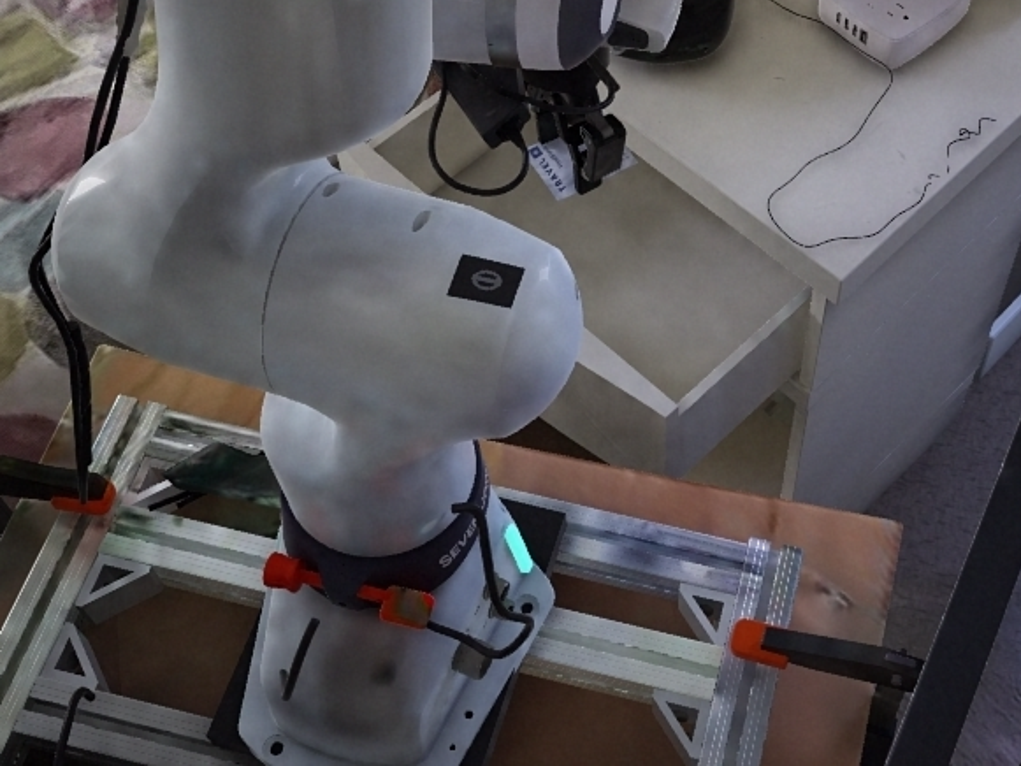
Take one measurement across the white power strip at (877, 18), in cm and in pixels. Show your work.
Physical size ≈ 12.4 cm
Edge pixels: (826, 23), (966, 12)
Size in the image = √((966 − 826)² + (23 − 12)²) = 140 px
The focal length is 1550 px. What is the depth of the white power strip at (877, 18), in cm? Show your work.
Distance = focal length × physical size / size in the image = 1550 × 12.4 / 140 = 137.3 cm
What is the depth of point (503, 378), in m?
0.677
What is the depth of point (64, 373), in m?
1.505
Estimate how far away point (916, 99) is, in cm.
133.1
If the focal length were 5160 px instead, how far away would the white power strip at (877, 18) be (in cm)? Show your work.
Distance = focal length × physical size / size in the image = 5160 × 12.4 / 140 = 457.0 cm
